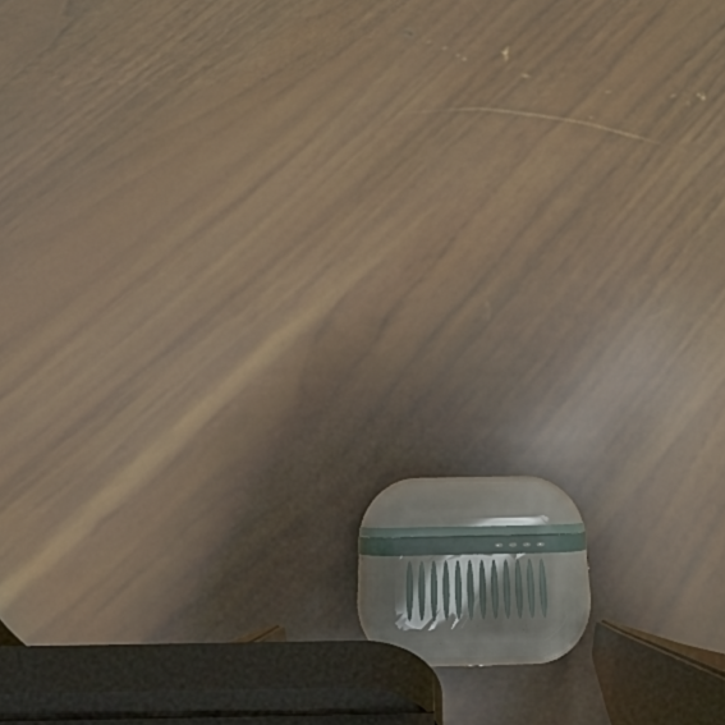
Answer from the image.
side-to-side offset of the white earbud case at (523, 570) from fingertips
Roughly is fine.
Answer: Maybe 2 cm right.
fingers to the surface at (657, 428) how far
Roughly is fine.
Answer: Looks like 9 cm.
Distance from the jaw tips to the white earbud case at (523, 570) along the approach axis? Roughly is fine.
Answer: That'd be 1 cm.
Operator question: how far should I jog the arm left/right and up/down to center on the surface at (136, 509)? Roughly is fine.
Answer: Approximately 9 cm left and 1 cm up.
